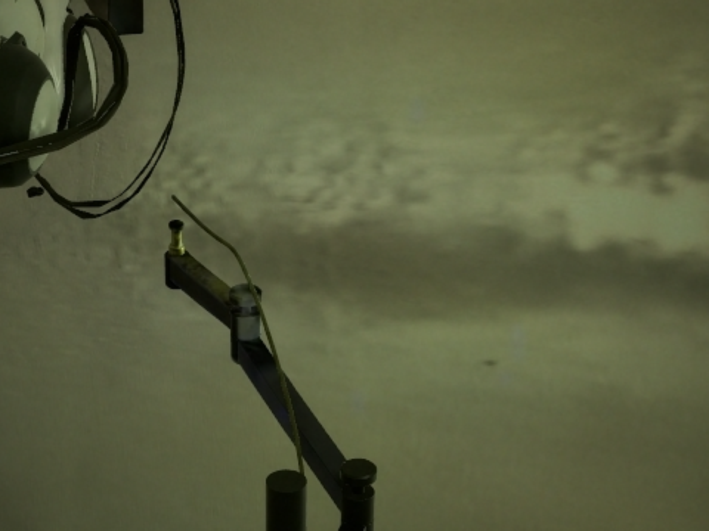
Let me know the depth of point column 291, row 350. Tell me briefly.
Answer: Looks like 2.78 meters.
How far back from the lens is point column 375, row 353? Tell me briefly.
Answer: Around 2.81 meters.
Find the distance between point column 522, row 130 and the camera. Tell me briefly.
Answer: Roughly 2.73 meters from the viewpoint.
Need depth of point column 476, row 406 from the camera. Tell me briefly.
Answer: Roughly 2.89 meters.
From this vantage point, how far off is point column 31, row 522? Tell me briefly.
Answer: About 2.80 meters.
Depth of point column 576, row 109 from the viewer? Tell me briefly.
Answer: Around 2.73 meters.
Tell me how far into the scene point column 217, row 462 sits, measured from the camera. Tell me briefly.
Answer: Close to 2.83 meters.
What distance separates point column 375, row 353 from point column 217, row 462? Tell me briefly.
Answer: ~0.22 meters
